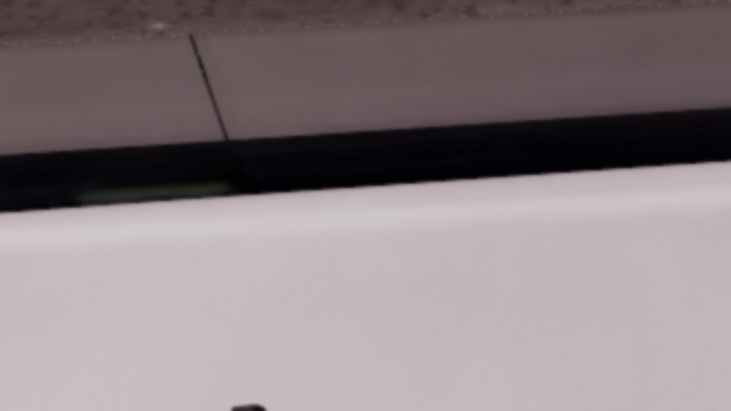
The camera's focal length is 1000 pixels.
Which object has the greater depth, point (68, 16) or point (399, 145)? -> Point (399, 145).
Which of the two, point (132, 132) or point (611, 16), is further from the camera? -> Point (132, 132).
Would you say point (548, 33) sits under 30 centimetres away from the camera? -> Yep.
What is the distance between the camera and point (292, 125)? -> 28.6 centimetres.
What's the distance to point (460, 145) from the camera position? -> 30.5 centimetres.
